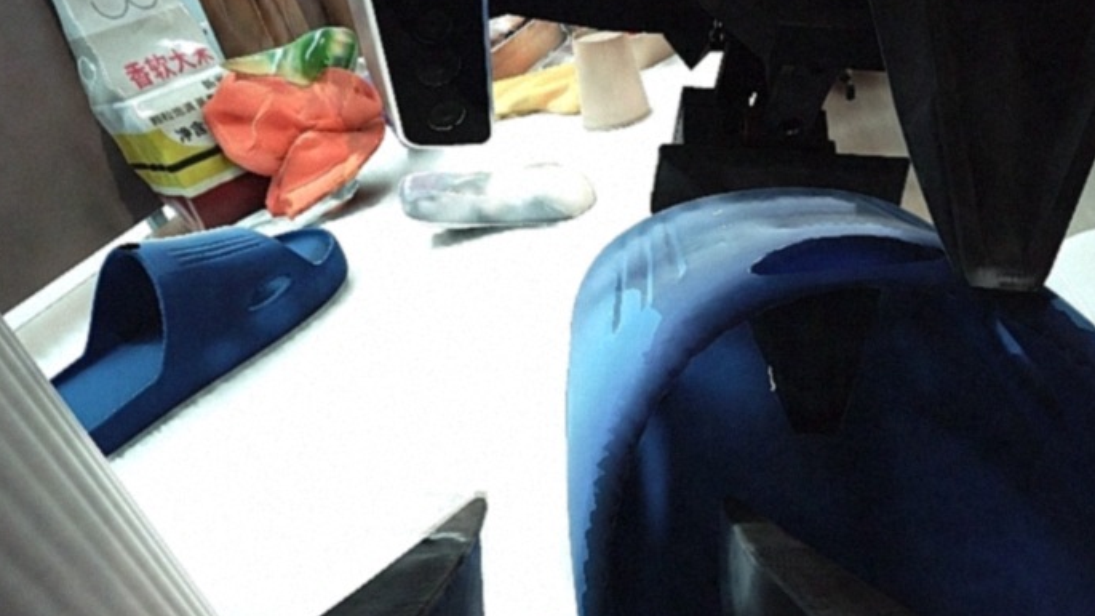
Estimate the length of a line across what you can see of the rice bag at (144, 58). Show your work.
True span: about 13.4 cm
Edges: (83, 86), (204, 33)
Apparent span = sqrt((204 - 83)^2 + (86 - 33)^2) = 132 px
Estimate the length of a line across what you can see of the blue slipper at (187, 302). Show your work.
True span: about 9.9 cm
Edges: (145, 240), (233, 369)
Apparent span = sqrt((233 - 145)^2 + (369 - 240)^2) = 156 px
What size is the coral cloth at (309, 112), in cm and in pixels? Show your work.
True span: about 15.6 cm
Edges: (237, 163), (361, 77)
Apparent span = sqrt((361 - 237)^2 + (163 - 77)^2) = 151 px
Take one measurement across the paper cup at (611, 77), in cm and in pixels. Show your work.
True span: about 6.3 cm
Edges: (577, 81), (640, 74)
Apparent span = sqrt((640 - 577)^2 + (81 - 74)^2) = 63 px
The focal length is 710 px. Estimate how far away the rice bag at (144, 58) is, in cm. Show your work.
Distance from the camera = focal length * true span / apparent span = 710 * 13.4 / 132 = 72.1 cm
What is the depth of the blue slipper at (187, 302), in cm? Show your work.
Distance from the camera = focal length * true span / apparent span = 710 * 9.9 / 156 = 45.1 cm
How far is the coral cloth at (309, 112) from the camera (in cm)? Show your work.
Distance from the camera = focal length * true span / apparent span = 710 * 15.6 / 151 = 73.4 cm
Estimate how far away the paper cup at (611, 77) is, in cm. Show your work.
Distance from the camera = focal length * true span / apparent span = 710 * 6.3 / 63 = 71.0 cm
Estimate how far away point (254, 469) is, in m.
0.39
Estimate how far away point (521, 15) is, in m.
0.17
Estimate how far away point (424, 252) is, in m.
0.57
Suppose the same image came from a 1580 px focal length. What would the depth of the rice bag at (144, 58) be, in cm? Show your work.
Distance from the camera = focal length * true span / apparent span = 1580 * 13.4 / 132 = 160.4 cm
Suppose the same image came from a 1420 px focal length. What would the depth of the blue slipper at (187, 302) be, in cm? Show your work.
Distance from the camera = focal length * true span / apparent span = 1420 * 9.9 / 156 = 90.1 cm
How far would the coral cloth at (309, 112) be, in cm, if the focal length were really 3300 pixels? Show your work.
Distance from the camera = focal length * true span / apparent span = 3300 * 15.6 / 151 = 340.9 cm
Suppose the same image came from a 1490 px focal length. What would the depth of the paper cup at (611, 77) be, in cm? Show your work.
Distance from the camera = focal length * true span / apparent span = 1490 * 6.3 / 63 = 149.0 cm
